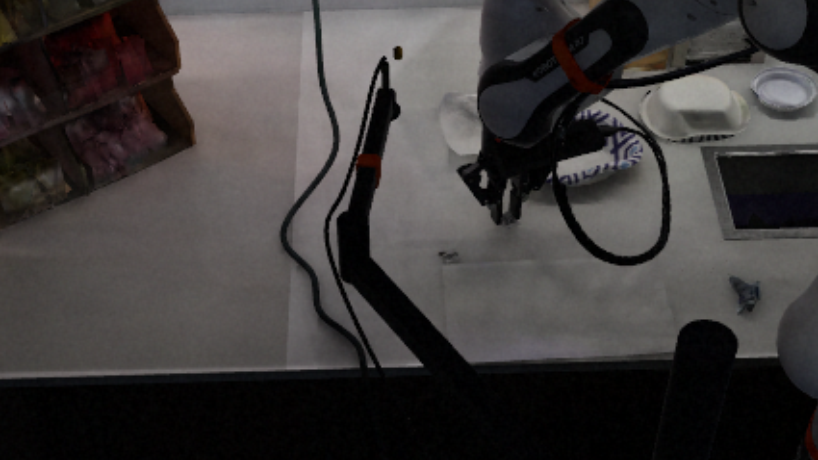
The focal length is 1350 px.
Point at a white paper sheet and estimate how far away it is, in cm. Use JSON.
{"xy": [526, 301], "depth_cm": 169.9}
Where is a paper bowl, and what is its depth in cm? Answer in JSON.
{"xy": [697, 101], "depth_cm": 189.6}
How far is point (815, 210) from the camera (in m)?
2.210
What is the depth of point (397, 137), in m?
1.930
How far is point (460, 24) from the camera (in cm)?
210.9
